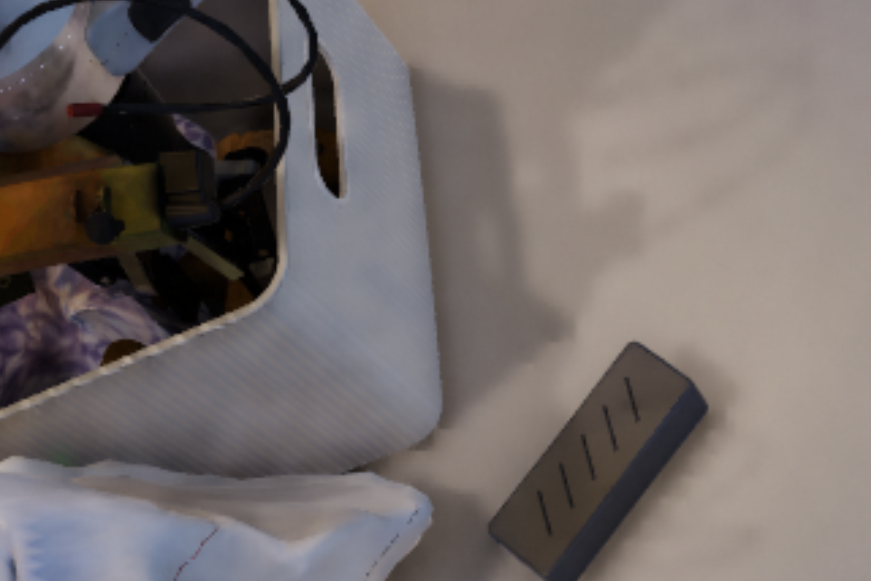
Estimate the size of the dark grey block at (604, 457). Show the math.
Physical span ≈ 12.3 cm
Edges: (523, 564), (675, 367)
Span in the image = √((675 - 523)² + (564 - 367)²) = 249 px
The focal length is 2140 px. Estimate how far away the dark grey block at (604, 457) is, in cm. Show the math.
Distance from the camera = focal length × physical span / span in the image = 2140 × 12.3 / 249 = 105.7 cm
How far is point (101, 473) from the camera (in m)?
1.077
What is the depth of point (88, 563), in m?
0.961
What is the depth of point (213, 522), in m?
1.008
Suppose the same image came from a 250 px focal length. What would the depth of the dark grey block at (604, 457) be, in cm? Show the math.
Distance from the camera = focal length × physical span / span in the image = 250 × 12.3 / 249 = 12.3 cm
